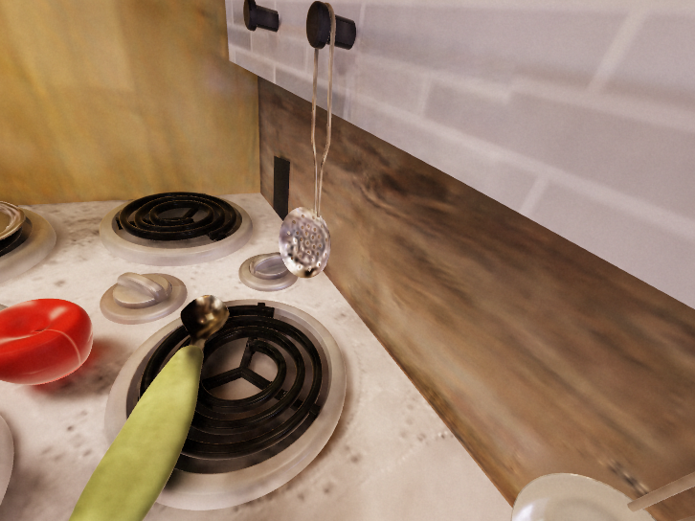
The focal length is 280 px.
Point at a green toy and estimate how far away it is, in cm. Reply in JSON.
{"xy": [139, 471], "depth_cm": 11.2}
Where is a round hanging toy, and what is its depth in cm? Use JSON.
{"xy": [284, 241], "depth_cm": 21.3}
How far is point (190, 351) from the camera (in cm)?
16.0
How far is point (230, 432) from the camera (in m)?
0.145
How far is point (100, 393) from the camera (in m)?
0.162
